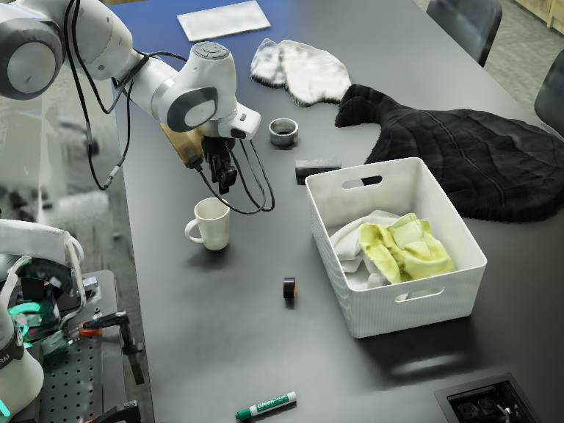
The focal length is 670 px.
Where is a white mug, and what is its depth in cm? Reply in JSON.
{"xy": [211, 232], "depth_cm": 157.0}
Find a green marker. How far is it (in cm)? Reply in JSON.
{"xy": [263, 407], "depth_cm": 126.4}
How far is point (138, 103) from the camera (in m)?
1.257
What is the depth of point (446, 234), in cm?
150.2
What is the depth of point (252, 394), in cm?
130.6
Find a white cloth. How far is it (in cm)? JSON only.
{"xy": [315, 80], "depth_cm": 213.3}
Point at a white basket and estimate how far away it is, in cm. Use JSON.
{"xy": [341, 208], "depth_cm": 163.9}
